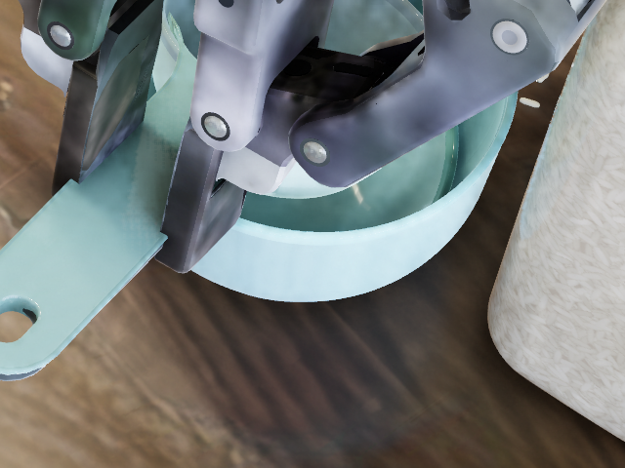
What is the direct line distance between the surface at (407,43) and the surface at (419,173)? 12.9 cm
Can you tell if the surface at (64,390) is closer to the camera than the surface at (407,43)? No
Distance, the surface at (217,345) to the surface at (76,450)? 4.2 cm
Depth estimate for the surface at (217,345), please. 43.8 cm
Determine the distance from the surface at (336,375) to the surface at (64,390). 6.2 cm
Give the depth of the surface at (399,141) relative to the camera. 30.5 cm
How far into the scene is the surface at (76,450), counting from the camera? 42.0 cm
